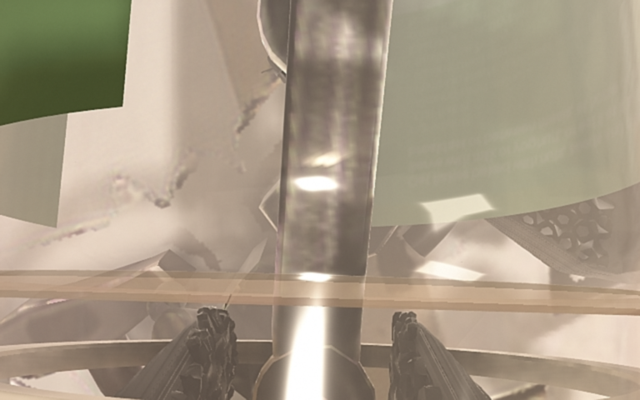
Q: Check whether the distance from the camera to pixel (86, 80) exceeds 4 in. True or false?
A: False
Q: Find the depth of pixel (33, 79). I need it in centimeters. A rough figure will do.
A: Approximately 4 cm.
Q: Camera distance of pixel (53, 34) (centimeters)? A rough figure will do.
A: Depth: 4 cm.
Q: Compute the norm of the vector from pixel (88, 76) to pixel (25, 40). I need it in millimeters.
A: Approximately 7 mm.
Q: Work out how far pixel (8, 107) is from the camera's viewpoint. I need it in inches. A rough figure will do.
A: The camera is 2 in from pixel (8, 107).
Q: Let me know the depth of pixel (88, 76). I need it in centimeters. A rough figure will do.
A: The depth is 4 cm.
